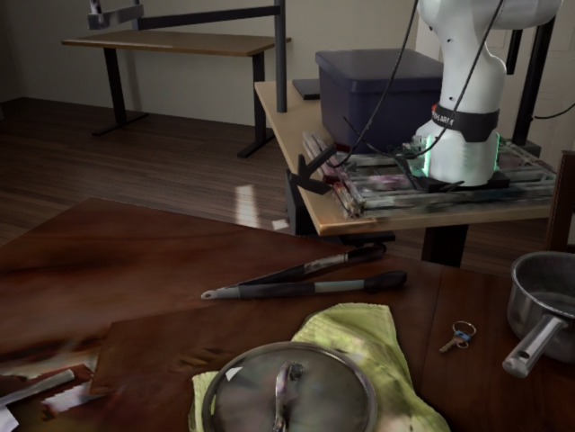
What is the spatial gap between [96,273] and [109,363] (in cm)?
21.9

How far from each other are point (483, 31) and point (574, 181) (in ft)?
0.98

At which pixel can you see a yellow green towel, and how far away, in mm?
[345,333], 621 mm

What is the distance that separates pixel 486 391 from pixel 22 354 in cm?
58.0

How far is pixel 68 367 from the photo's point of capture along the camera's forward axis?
0.60 metres

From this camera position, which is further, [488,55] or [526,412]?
[488,55]

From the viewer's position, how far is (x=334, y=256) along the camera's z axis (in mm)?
794

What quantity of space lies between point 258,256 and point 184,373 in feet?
0.92

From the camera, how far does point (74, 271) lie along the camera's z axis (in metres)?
0.79

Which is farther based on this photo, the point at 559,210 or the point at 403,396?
the point at 559,210

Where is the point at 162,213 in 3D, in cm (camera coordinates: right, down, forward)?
(-25.4, -0.5, 97.7)

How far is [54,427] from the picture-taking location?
0.53m

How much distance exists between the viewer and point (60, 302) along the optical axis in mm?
719

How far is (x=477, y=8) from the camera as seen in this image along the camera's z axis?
31.61 inches

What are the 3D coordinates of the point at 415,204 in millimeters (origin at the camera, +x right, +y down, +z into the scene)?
(251, -22, 945)

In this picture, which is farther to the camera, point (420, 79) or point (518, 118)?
point (518, 118)

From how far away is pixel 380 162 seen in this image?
110.1 cm

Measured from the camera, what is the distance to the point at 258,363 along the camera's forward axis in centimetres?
59.6
